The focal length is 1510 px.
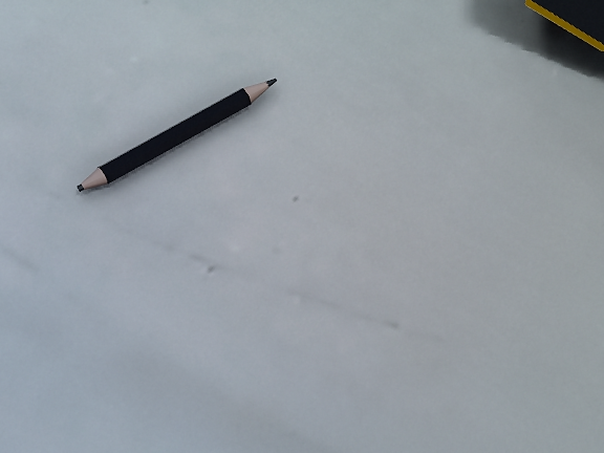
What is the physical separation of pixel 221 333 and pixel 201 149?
0.069 metres

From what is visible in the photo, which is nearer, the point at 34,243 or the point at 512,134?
the point at 34,243

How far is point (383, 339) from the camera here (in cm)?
50.0

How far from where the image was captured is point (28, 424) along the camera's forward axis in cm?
47.8

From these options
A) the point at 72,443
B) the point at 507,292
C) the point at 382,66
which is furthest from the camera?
the point at 382,66

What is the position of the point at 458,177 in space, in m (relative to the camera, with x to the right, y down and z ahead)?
(0.055, -0.017, 0.528)

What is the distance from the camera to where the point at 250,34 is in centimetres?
54.6

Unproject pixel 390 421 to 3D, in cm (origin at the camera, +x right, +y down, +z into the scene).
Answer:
(2.9, 6.3, 48.9)

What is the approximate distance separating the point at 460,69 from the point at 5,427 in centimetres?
20.6

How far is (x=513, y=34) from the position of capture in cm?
55.5

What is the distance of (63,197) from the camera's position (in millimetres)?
512

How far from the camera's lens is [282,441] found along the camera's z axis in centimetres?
48.3

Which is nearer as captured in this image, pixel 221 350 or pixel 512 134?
pixel 221 350

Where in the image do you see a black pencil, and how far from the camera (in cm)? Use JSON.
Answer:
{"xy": [184, 129], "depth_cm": 51.9}

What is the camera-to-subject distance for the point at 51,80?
0.531m

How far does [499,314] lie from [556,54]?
0.351ft

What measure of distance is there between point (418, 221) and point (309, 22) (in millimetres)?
87

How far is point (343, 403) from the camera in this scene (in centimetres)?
49.0
